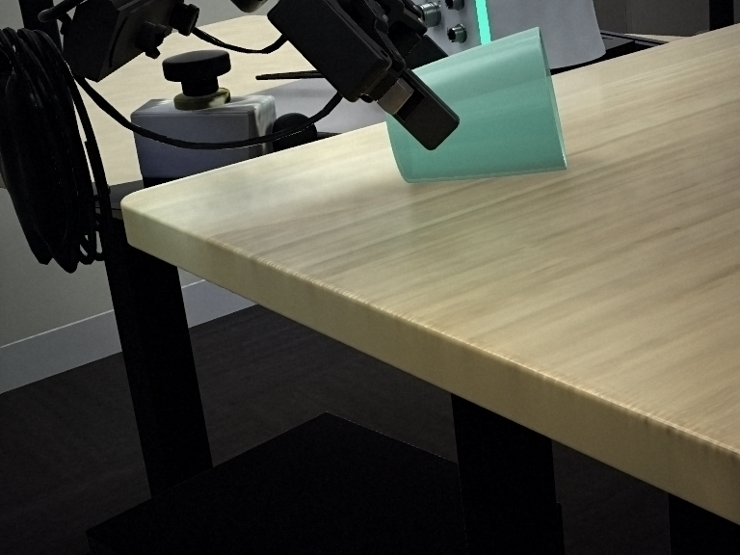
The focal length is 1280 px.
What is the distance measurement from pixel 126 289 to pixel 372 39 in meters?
1.284

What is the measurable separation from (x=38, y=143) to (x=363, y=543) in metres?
0.819

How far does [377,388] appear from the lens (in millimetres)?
2578

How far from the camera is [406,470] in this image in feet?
5.937

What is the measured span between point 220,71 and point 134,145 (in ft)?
1.092

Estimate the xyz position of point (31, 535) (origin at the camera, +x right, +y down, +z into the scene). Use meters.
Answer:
(-0.577, 0.439, 2.187)

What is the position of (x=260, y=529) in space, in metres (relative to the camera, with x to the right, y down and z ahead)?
(-0.145, 0.335, 1.705)

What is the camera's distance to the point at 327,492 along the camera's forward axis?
1777mm

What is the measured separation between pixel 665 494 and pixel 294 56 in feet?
3.112

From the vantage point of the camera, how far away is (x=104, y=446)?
2477 mm

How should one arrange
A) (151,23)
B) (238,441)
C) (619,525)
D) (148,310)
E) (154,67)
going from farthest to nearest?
1. (238,441)
2. (619,525)
3. (148,310)
4. (154,67)
5. (151,23)

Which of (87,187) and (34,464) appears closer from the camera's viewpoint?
(87,187)

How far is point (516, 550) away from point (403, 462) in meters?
0.470

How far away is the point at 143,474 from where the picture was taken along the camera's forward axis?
2349 millimetres

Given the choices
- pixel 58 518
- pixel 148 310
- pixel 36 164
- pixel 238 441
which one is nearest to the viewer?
pixel 36 164

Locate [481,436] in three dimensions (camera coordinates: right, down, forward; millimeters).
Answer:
(117, 166, 1345)

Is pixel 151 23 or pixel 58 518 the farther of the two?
pixel 58 518

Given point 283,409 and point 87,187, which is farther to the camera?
point 283,409

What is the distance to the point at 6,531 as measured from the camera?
221.0 cm

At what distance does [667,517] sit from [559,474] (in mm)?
224

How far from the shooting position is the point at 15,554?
2133 millimetres

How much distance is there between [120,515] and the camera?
1784mm

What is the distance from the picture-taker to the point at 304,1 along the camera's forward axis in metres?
0.597
